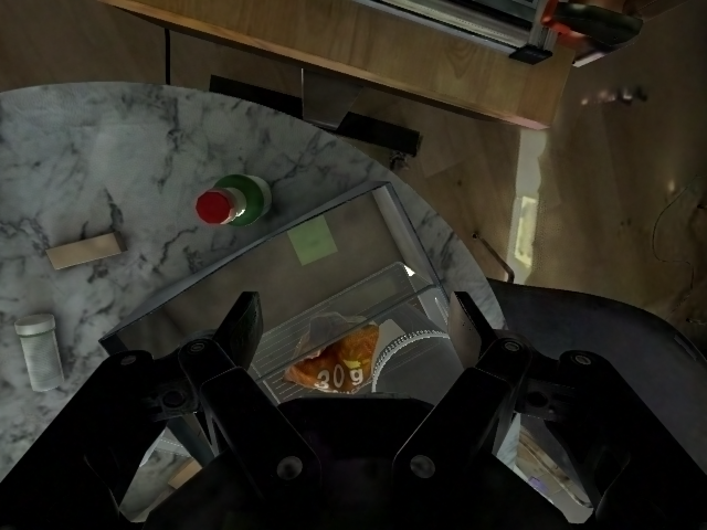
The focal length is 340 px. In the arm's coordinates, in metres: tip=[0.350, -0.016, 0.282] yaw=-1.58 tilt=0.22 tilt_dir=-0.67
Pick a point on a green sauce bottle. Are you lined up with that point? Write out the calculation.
Green sauce bottle: pixel (249, 200)
Where the gripper would land: (324, 226)
Offset right in the image ≈ -0.072 m
Offset up in the image ≈ 0.038 m
Image right, in the arm's axes = (cos(yaw), sin(yaw)) = (cos(-1.58), sin(-1.58)) = (-0.009, -1.000)
Image up, in the arm's axes = (-sin(yaw), cos(yaw)) = (1.000, -0.009)
Move = offset right * image right + offset up * image up = -0.072 * (-0.009, -1.000) + 0.038 * (1.000, -0.009) = (0.039, 0.072) m
Goal = tip + move = (0.350, -0.016) + (0.039, 0.072) = (0.389, 0.056) m
Distance to move = sqrt(0.039^2 + 0.072^2) = 0.082 m
Lined up (within 0.02 m)? 0.082 >= 0.02, so no
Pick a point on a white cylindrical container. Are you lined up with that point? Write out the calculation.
White cylindrical container: pixel (49, 354)
Where the gripper would land: (324, 226)
Offset right in the image ≈ -0.327 m
Offset up in the image ≈ -0.142 m
Image right, in the arm's axes = (cos(yaw), sin(yaw)) = (cos(-1.58), sin(-1.58)) = (-0.009, -1.000)
Image up, in the arm's axes = (-sin(yaw), cos(yaw)) = (1.000, -0.009)
Move = offset right * image right + offset up * image up = -0.327 * (-0.009, -1.000) + (-0.142) * (1.000, -0.009) = (-0.139, 0.328) m
Goal = tip + move = (0.350, -0.016) + (-0.139, 0.328) = (0.211, 0.312) m
Distance to move = sqrt((-0.139)^2 + 0.328^2) = 0.356 m
Lined up (within 0.02 m)? 0.356 >= 0.02, so no
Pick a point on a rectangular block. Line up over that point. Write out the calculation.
Rectangular block: pixel (57, 260)
Where the gripper would land: (324, 226)
Offset right in the image ≈ -0.302 m
Offset up in the image ≈ -0.031 m
Image right, in the arm's axes = (cos(yaw), sin(yaw)) = (cos(-1.58), sin(-1.58)) = (-0.009, -1.000)
Image up, in the arm's axes = (-sin(yaw), cos(yaw)) = (1.000, -0.009)
Move = offset right * image right + offset up * image up = -0.302 * (-0.009, -1.000) + (-0.031) * (1.000, -0.009) = (-0.028, 0.302) m
Goal = tip + move = (0.350, -0.016) + (-0.028, 0.302) = (0.322, 0.286) m
Distance to move = sqrt((-0.028)^2 + 0.302^2) = 0.303 m
Already lined up (within 0.02 m)? 0.303 >= 0.02, so no
